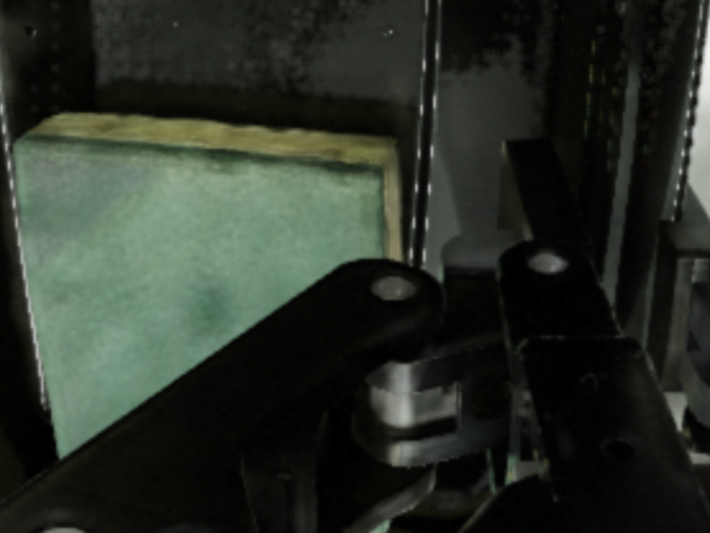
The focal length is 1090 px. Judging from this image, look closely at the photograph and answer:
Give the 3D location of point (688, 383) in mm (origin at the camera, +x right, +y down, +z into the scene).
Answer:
(42, 15, 138)

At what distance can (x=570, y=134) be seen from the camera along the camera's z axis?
6.66 inches

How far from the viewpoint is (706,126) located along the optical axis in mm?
313

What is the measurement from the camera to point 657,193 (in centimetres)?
14.1

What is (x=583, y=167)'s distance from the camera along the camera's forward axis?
157 millimetres

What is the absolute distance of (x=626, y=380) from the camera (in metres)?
0.099

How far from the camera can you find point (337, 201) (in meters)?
0.186

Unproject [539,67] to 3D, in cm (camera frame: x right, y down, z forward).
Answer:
(3.3, -3.5, 18.8)

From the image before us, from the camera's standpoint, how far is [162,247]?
0.200m

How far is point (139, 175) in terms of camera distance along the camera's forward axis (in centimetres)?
19.5

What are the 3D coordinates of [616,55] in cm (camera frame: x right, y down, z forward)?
(3.4, -2.8, 13.9)

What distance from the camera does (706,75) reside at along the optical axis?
1.005 feet
